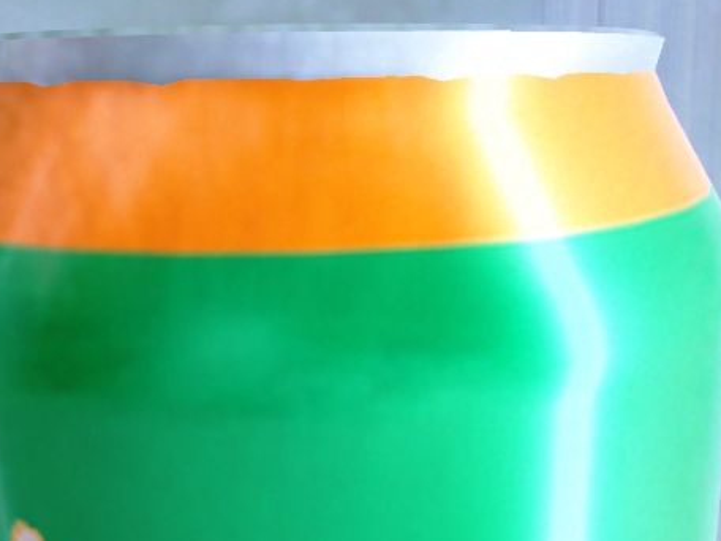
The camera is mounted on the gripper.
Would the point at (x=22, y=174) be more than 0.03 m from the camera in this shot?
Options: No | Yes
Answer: Yes
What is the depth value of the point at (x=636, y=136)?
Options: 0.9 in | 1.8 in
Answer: 1.8 in
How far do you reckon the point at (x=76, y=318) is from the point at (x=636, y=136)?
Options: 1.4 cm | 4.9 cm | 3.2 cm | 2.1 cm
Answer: 3.2 cm
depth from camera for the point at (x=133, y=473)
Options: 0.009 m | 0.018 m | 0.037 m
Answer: 0.037 m
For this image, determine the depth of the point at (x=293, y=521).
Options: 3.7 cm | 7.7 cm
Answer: 3.7 cm
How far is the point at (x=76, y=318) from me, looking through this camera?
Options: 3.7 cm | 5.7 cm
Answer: 3.7 cm
